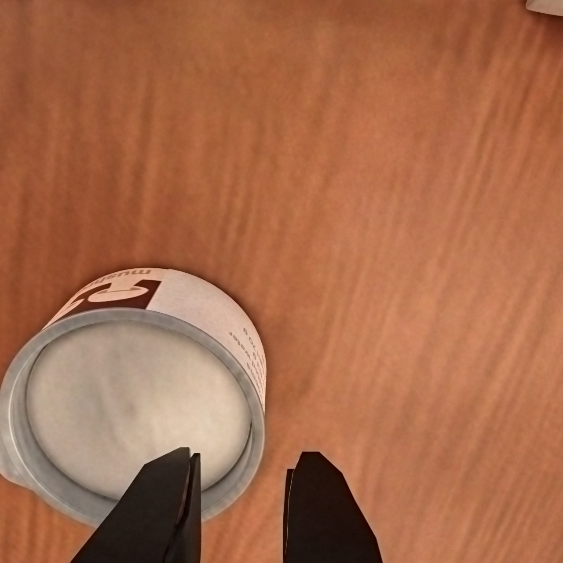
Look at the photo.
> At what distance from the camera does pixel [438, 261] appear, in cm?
15.7 centimetres
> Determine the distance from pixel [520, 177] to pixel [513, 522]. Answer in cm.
11.9 centimetres
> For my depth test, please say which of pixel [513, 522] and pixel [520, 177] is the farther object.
Pixel [513, 522]
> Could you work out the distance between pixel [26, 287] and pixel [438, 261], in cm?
11.8 centimetres
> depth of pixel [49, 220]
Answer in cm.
15.3 centimetres
